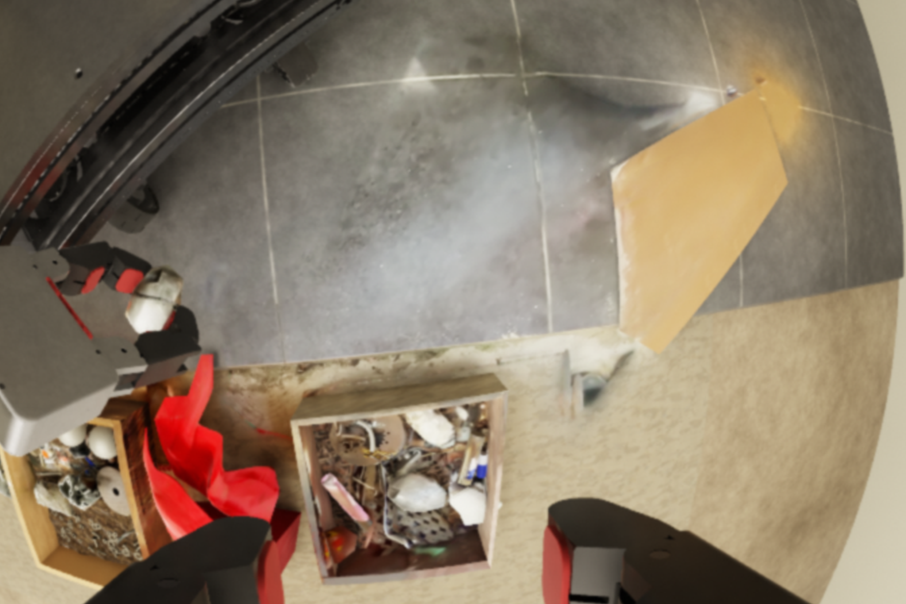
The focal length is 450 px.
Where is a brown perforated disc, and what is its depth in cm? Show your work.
Location: (392, 435)
Edges: (332, 446), (406, 436)
Size in pixels = √((406 − 332)² + (446 − 436)²) = 75 px
True size ≈ 11.9 cm
Depth = focal length × true size ÷ size in pixels = 450 × 11.9 ÷ 75 = 71.4 cm
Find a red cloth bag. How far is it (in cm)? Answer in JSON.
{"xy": [207, 472], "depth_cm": 64.5}
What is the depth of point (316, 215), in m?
0.659
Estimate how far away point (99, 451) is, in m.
0.610
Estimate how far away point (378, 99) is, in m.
0.640
